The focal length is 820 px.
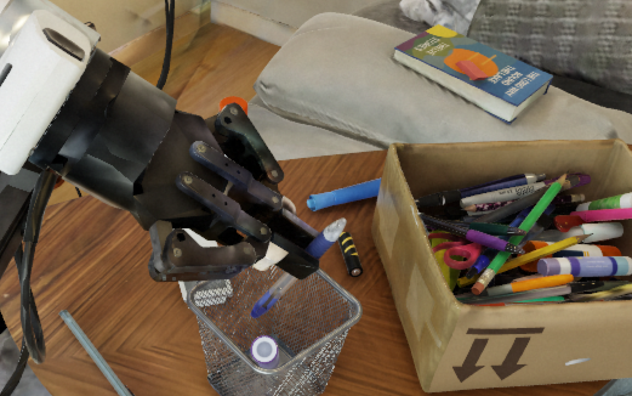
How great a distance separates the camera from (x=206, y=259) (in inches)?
18.17

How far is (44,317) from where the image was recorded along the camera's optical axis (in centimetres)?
68.7

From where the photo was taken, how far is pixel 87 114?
1.427 ft

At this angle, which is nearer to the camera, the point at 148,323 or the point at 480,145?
the point at 148,323

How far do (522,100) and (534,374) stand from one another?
80.0cm

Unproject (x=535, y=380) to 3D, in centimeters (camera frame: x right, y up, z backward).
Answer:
(18.2, -15.2, -67.6)

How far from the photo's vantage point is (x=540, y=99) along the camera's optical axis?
148.0 centimetres

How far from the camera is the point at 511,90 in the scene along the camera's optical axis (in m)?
1.407

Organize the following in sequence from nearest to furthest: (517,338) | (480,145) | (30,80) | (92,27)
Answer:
(30,80) → (517,338) → (480,145) → (92,27)

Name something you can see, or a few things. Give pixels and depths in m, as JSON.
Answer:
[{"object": "pink scissors", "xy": [460, 243], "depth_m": 0.722}, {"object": "book", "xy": [491, 92], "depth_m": 1.385}]

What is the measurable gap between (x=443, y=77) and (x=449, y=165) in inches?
27.25

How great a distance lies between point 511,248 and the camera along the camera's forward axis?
694 mm

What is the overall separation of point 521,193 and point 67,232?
429mm

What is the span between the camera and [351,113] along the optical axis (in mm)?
1402

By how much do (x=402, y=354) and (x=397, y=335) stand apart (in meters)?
0.020

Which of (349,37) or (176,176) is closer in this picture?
(176,176)

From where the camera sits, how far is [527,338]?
2.053ft

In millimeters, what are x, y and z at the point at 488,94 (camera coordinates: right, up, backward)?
(291, 175, -1391)
